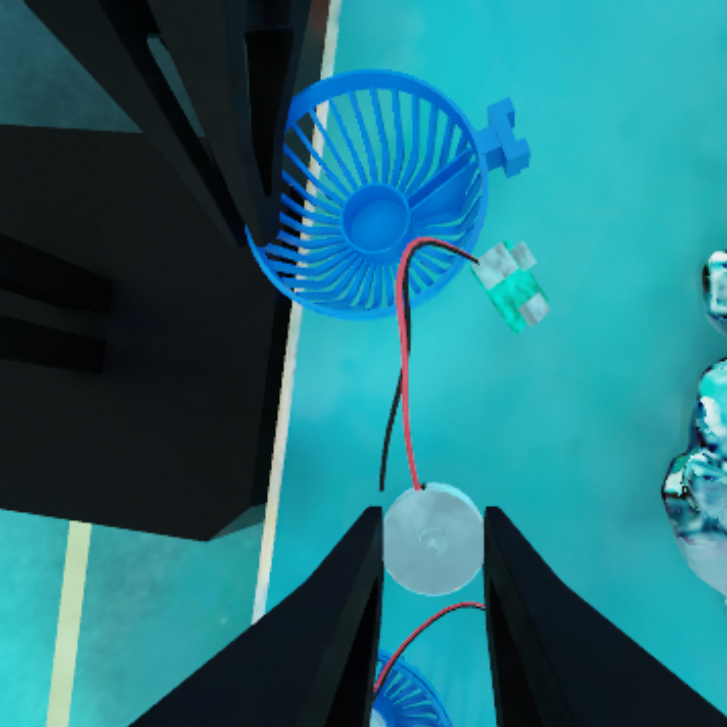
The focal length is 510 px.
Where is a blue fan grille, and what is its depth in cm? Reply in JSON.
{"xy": [368, 244], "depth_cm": 20.5}
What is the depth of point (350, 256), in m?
0.204
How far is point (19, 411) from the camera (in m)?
0.797
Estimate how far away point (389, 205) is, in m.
0.204
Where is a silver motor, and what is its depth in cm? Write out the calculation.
Pixel: (419, 558)
Opposite edges: (433, 482), (433, 596)
Size in the image = 596 - 482 = 114 px
Actual size ≈ 2.5 cm
Depth = focal length · actual size / size in the image = 510 · 2.5 / 114 = 11.2 cm
